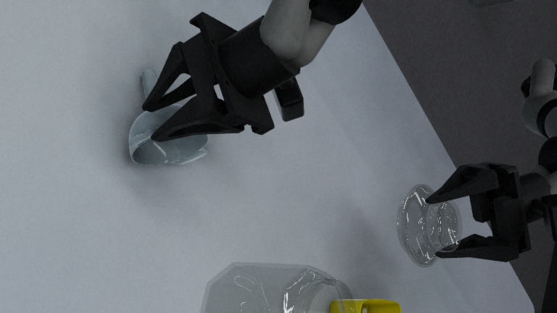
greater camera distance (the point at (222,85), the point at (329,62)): the point at (329,62)
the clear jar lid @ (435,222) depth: 30 inches
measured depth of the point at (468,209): 51 inches
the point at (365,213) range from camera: 40 inches
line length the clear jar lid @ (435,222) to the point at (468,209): 22 inches
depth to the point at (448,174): 49 inches
